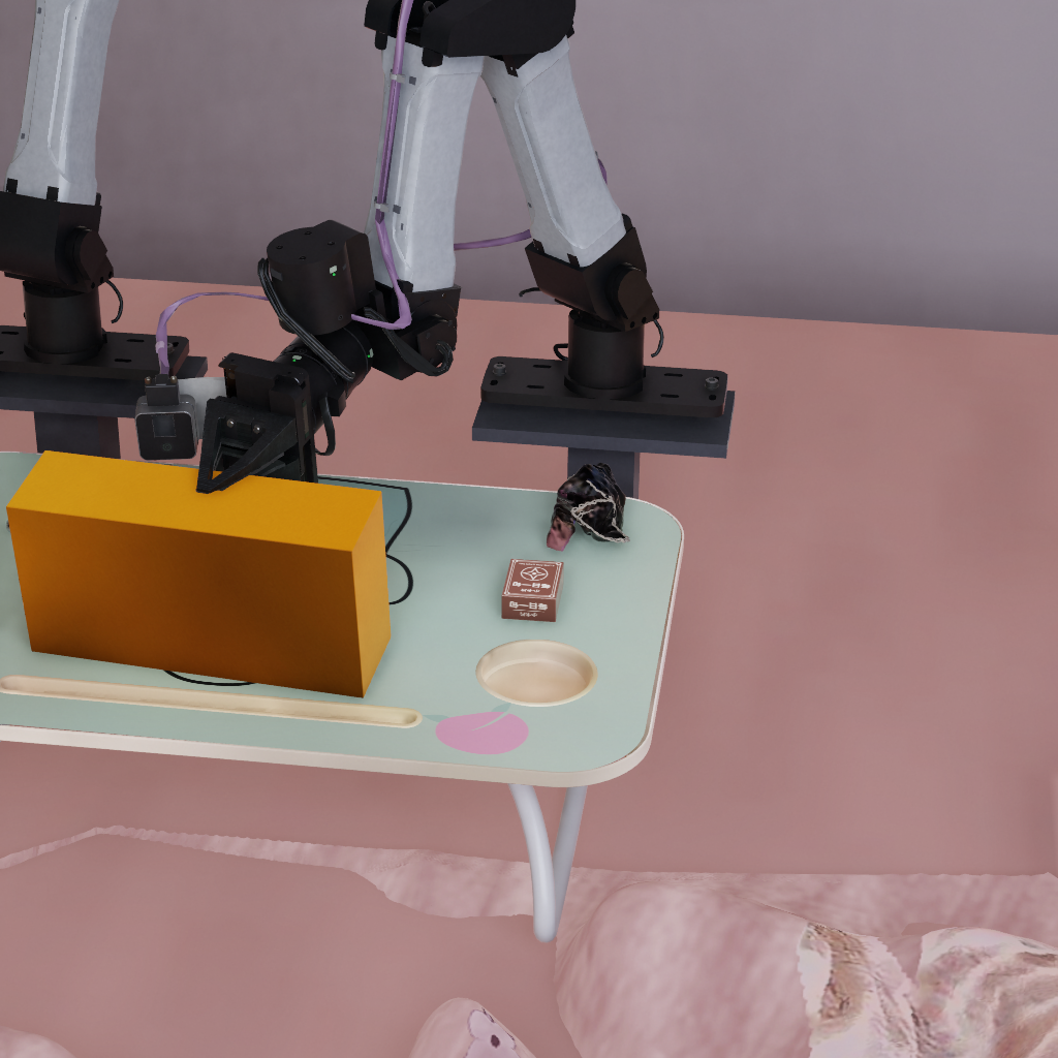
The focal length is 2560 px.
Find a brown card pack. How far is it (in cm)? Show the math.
Location: (522, 584)
Opposite edges: (503, 588), (561, 592)
Apparent span = √((561 - 503)² + (592 - 588)²) = 58 px
Real span ≈ 4.5 cm
Depth = focal length · real span / apparent span = 2560 · 4.5 / 58 = 198.6 cm
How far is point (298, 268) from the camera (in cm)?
180.3
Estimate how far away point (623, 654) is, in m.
1.815
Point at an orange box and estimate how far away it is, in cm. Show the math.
Location: (254, 554)
Opposite edges: (13, 550), (388, 596)
Apparent span = √((388 - 13)² + (596 - 550)²) = 378 px
Real span ≈ 25.9 cm
Depth = focal length · real span / apparent span = 2560 · 25.9 / 378 = 175.4 cm
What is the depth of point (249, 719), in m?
1.738
